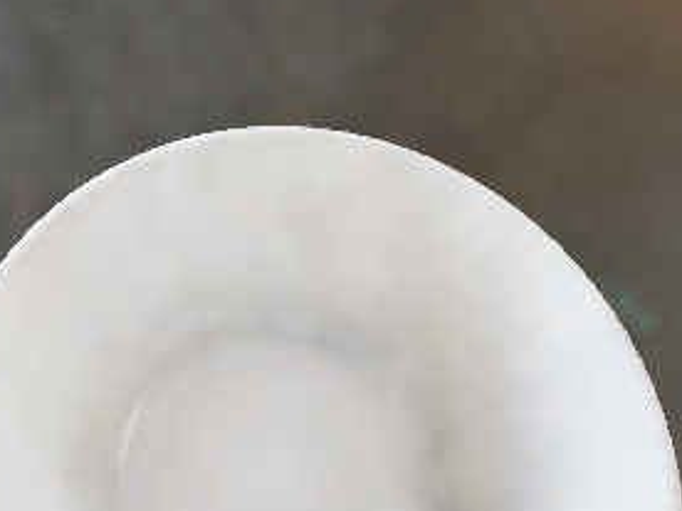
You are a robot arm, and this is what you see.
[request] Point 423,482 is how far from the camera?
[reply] 25.5 cm
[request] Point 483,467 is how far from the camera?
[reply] 24.7 cm
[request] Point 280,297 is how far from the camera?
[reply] 26.0 cm
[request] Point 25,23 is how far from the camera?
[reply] 30.4 cm
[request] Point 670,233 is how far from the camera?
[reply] 30.9 cm
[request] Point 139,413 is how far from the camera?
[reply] 24.8 cm
